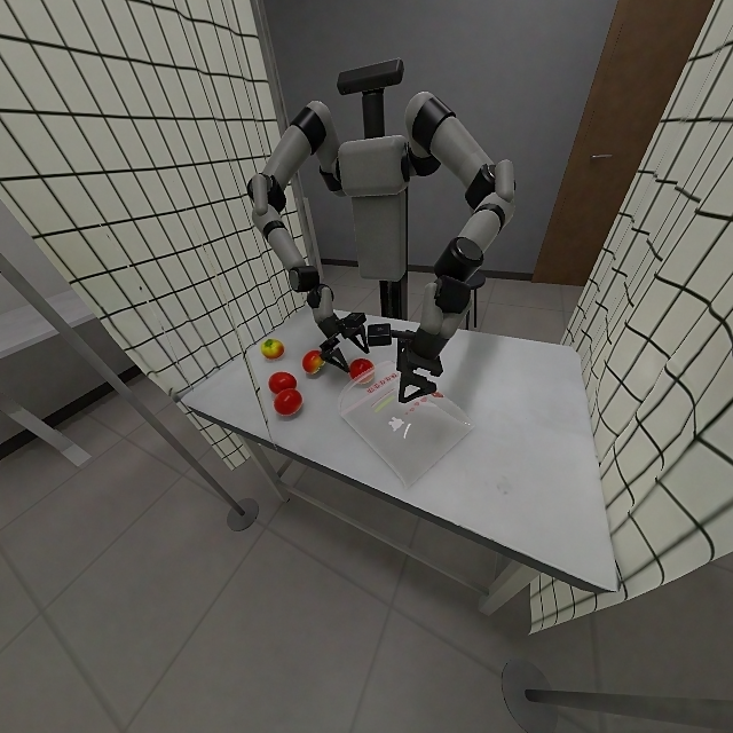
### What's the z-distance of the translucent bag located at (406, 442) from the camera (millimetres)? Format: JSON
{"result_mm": 506}

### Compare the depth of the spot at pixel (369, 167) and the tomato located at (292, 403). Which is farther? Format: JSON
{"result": "spot at pixel (369, 167)"}

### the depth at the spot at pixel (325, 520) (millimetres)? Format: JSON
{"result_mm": 1167}

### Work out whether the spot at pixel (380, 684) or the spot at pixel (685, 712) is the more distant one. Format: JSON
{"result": "spot at pixel (380, 684)"}

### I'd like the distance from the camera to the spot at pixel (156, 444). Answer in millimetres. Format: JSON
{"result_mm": 1582}

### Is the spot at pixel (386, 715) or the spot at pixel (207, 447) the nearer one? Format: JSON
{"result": "spot at pixel (386, 715)"}

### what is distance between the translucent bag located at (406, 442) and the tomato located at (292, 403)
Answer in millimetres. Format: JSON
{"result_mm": 297}

